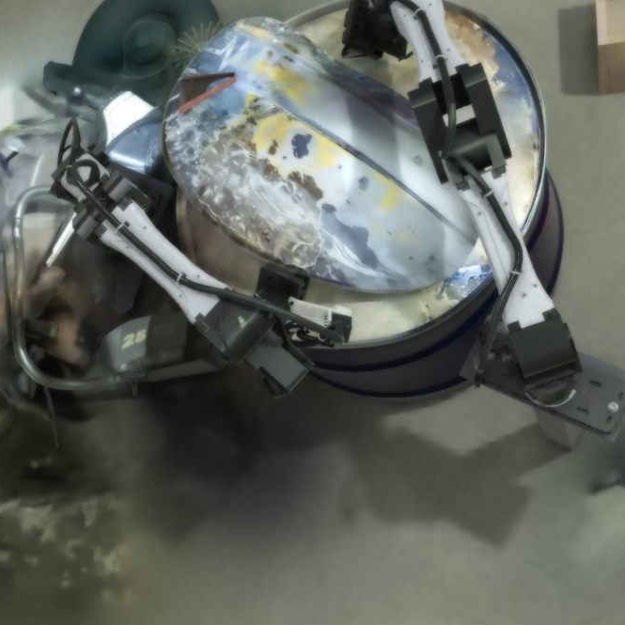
Operator: Compare the depth of the spot at x=31, y=167 and the curved metal tube seen at x=37, y=369; which is closer to the camera? Tell me briefly.
Robot: The curved metal tube seen at x=37, y=369, it seems.
Operator: How far away does the spot at x=347, y=94 sit from the point where this was shot? Tell me briefly.
Robot: Close to 1.37 m.
Operator: Find the distance between the curved metal tube seen at x=37, y=369 and the spot at x=205, y=75. Tell me briefly.
Robot: Roughly 0.75 m in a straight line.
Operator: Depth of the spot at x=205, y=75 from the viewer? Tell me briefly.
Robot: 1.39 m or so.
Operator: What is the distance between the camera and the spot at x=289, y=47? Tell me briefly.
Robot: 1.39 m.
